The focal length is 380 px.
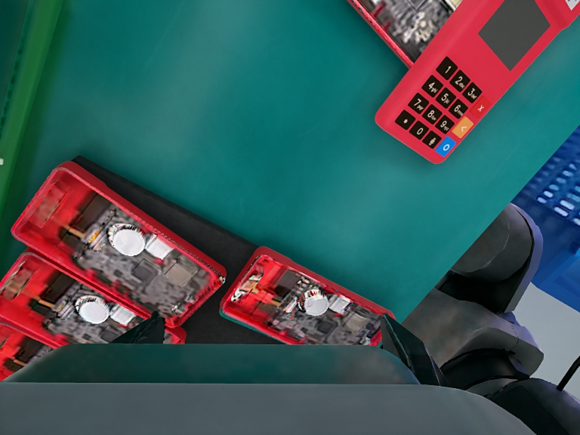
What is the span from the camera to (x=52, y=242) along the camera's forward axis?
0.837ft

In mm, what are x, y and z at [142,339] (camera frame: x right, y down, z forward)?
(-48, 39, 122)

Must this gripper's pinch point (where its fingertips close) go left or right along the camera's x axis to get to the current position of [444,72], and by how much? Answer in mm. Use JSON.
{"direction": "right", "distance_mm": 91}

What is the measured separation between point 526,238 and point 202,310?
318 millimetres

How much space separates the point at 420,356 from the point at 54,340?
0.277 meters

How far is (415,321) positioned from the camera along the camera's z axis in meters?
0.422

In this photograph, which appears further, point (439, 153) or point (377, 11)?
point (439, 153)

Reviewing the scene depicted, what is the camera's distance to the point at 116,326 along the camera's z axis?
28.4 centimetres

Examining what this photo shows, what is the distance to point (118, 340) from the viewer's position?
4.81 inches

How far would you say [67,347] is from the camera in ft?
0.126

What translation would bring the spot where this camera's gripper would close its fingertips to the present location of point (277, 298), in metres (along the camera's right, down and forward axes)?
(-0.002, 0.024, 0.146)

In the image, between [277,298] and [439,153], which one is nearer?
[439,153]

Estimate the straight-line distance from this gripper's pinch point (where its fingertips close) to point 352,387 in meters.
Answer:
0.119

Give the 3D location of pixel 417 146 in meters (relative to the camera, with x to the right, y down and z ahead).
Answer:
(0.079, -0.044, 0.235)

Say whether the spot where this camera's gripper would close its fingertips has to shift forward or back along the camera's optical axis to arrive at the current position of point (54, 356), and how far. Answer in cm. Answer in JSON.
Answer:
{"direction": "back", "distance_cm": 10.6}

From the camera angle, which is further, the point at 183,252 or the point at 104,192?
the point at 183,252

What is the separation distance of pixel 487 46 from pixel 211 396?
0.237 metres

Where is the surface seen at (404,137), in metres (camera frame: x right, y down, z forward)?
(0.068, -0.048, 0.227)

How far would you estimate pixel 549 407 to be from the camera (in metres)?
0.262

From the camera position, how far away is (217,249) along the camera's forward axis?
27.2cm

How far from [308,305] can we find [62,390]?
265mm

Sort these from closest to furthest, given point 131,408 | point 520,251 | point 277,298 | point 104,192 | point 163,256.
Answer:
point 131,408, point 104,192, point 163,256, point 277,298, point 520,251

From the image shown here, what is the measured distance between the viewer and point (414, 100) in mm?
211

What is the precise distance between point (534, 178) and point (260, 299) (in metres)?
0.940

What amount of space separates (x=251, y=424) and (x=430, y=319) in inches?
16.60

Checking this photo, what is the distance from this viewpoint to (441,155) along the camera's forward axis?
0.801 ft

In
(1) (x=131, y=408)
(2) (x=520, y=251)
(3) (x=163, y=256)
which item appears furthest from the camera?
(2) (x=520, y=251)
